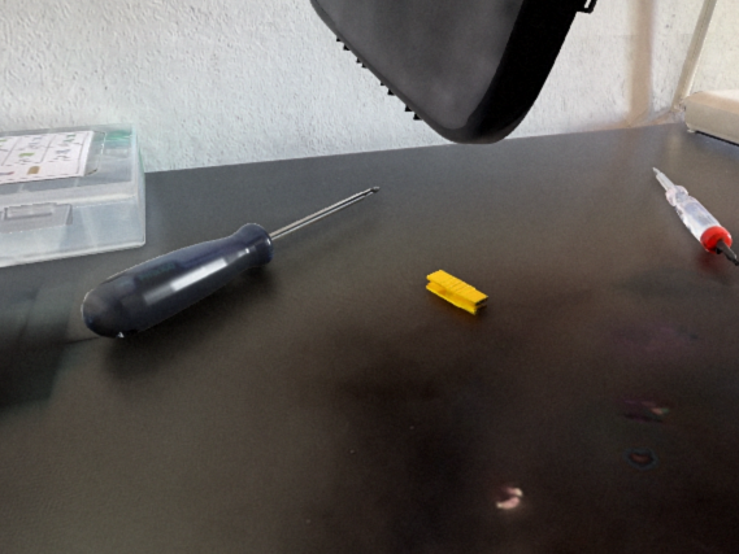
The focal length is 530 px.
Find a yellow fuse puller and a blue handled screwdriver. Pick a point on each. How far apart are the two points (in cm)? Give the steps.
Yellow fuse puller: at (456, 288), depth ~ 24.3 cm
Blue handled screwdriver: at (162, 288), depth ~ 21.5 cm
Gap across the image ~ 12.1 cm
Depth gap = 24.3 - 21.5 = 2.8 cm
Distance = sqrt(gap across the image**2 + depth gap**2) = sqrt(12.1**2 + 2.8**2) = 12.4 cm
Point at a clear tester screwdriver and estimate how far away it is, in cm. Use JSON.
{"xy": [707, 230], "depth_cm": 29.3}
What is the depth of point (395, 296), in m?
0.248
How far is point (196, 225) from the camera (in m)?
0.310
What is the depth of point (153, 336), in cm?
21.8
